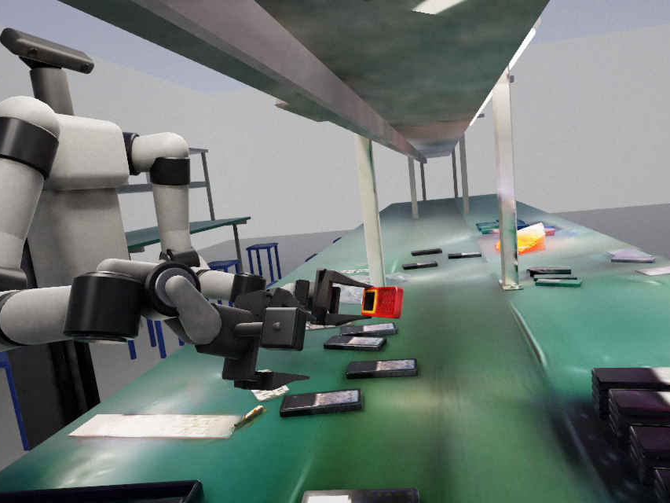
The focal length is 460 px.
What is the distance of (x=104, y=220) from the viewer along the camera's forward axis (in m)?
0.94

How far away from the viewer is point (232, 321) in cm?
51.0

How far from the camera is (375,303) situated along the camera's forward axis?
30.92 inches

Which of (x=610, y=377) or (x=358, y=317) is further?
(x=358, y=317)

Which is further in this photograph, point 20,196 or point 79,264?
point 79,264

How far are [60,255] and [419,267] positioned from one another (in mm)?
1137

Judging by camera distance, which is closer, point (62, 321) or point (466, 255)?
point (62, 321)

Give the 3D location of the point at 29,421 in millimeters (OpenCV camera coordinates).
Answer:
(-635, 354, 982)

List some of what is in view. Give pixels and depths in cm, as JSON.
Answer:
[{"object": "long white sticker strip", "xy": [167, 423], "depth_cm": 71.9}, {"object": "rectangular post", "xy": [367, 189], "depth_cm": 130.5}]

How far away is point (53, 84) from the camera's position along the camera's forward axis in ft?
2.85

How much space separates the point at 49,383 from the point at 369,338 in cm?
65.4

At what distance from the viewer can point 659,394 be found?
1.736 ft

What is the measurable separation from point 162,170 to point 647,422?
978 mm

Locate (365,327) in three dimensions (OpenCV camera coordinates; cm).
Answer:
(7.0, 17.1, 103.0)

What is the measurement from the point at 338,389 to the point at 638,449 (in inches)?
17.06

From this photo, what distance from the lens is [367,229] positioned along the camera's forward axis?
133.0 cm

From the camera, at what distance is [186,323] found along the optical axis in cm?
48.0

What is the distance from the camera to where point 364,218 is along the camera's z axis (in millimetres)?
1326
